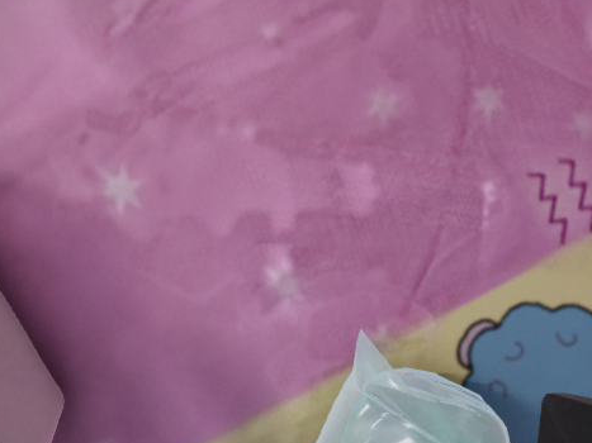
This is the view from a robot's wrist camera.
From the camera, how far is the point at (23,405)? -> 15.3 cm.
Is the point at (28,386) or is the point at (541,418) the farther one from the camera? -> The point at (28,386).
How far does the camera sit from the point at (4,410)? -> 14.5 cm.
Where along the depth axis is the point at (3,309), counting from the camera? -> 16.4 cm.
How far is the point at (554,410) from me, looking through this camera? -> 8.2 cm.
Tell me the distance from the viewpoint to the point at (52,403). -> 16.5 cm.
